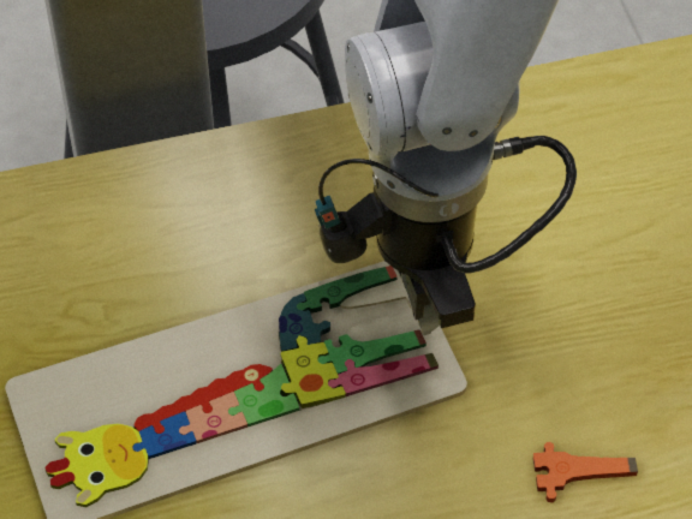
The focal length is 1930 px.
point-to-point distance the giraffe puzzle board at x=227, y=341–the spot at pixel x=342, y=381	0.09 m
foreground pick, the spot at pixel x=85, y=144 vs the spot at pixel x=250, y=4	the spot at pixel x=85, y=144
distance camera to the giraffe puzzle board at x=227, y=341	1.44 m
the spot at pixel x=342, y=381 depth value	1.42 m
the spot at pixel x=651, y=133 vs the spot at pixel x=294, y=515 closest	the spot at pixel x=294, y=515
the spot at pixel x=473, y=248 depth from viewpoint	1.50 m
